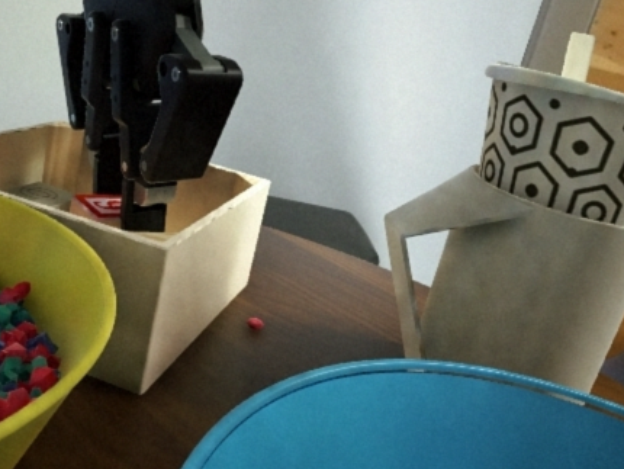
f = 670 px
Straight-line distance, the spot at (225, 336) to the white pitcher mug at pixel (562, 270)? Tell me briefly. About 151 mm.
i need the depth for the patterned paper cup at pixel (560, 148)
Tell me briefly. I'd estimate 253 mm.
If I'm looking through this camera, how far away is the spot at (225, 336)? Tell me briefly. 317 mm or so.
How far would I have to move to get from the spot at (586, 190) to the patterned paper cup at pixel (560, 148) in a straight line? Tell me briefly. approx 18 mm
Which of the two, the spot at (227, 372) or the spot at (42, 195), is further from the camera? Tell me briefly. The spot at (42, 195).
